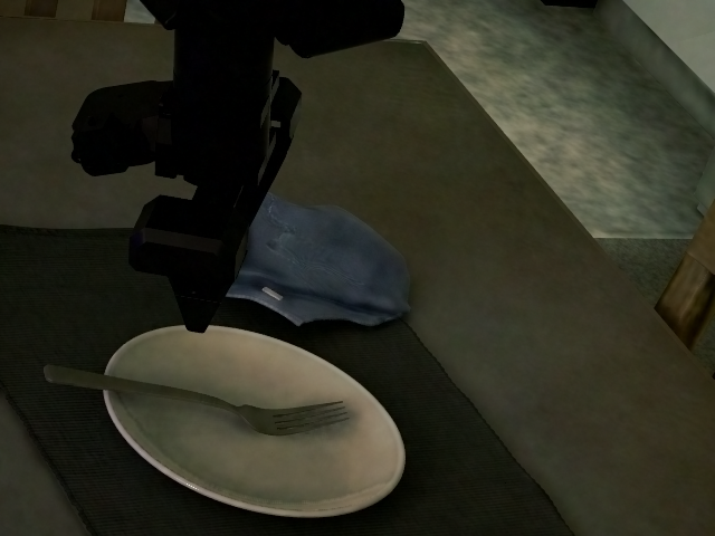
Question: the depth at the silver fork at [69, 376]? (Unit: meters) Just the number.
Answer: 1.70

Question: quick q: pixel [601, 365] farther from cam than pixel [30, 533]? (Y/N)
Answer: Y

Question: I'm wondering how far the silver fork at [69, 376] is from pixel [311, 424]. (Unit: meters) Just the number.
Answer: 0.17

